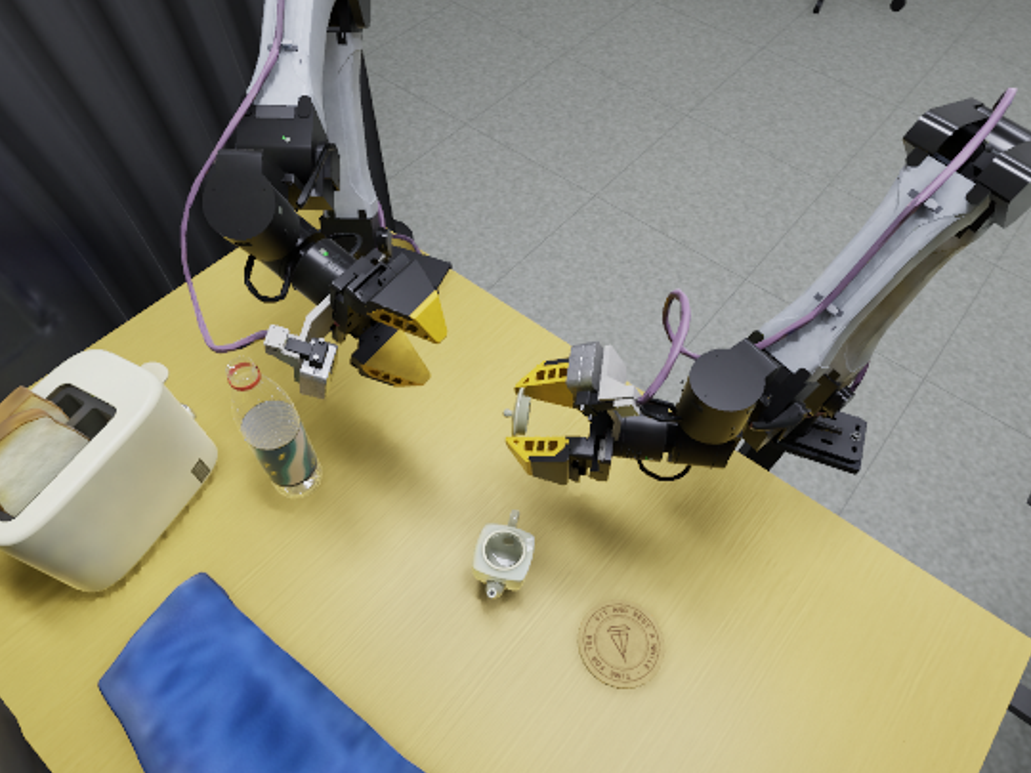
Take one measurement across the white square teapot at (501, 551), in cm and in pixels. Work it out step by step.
Actual size ≈ 7.7 cm
Edge pixels: (486, 524), (521, 586)
Apparent size = sqrt((521 - 486)^2 + (586 - 524)^2) = 71 px
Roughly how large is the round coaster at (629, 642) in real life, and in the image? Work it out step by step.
Actual size ≈ 9.7 cm
Edge pixels: (621, 599), (621, 689)
Apparent size = 689 - 599 = 90 px
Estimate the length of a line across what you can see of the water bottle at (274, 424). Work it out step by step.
Actual size ≈ 6.1 cm
Edge pixels: (244, 440), (297, 413)
Apparent size = sqrt((297 - 244)^2 + (440 - 413)^2) = 59 px
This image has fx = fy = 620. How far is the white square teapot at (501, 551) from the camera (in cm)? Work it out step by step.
Depth = focal length * actual size / apparent size = 620 * 7.7 / 71 = 67.2 cm
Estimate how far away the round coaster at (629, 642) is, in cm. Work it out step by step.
Depth = focal length * actual size / apparent size = 620 * 9.7 / 90 = 66.8 cm
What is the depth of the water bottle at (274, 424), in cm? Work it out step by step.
Depth = focal length * actual size / apparent size = 620 * 6.1 / 59 = 64.1 cm
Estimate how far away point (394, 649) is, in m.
0.690
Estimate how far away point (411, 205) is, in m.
2.081
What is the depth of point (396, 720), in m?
0.656
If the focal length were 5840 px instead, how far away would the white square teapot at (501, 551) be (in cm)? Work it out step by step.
Depth = focal length * actual size / apparent size = 5840 * 7.7 / 71 = 633.4 cm
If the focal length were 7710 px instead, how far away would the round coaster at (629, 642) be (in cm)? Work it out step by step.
Depth = focal length * actual size / apparent size = 7710 * 9.7 / 90 = 831.0 cm
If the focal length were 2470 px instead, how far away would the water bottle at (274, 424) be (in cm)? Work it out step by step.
Depth = focal length * actual size / apparent size = 2470 * 6.1 / 59 = 255.4 cm
